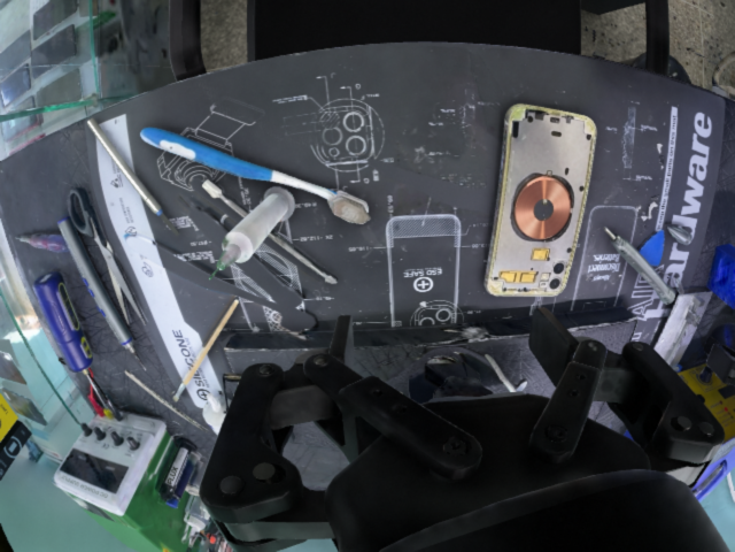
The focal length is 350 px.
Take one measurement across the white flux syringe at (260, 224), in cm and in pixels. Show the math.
True size ≈ 1.7 cm
Edge pixels: (249, 213), (269, 233)
Size in pixels = sqrt((269 - 249)^2 + (233 - 213)^2) = 28 px
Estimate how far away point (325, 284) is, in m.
0.281
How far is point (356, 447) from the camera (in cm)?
9.5
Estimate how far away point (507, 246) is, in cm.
25.0
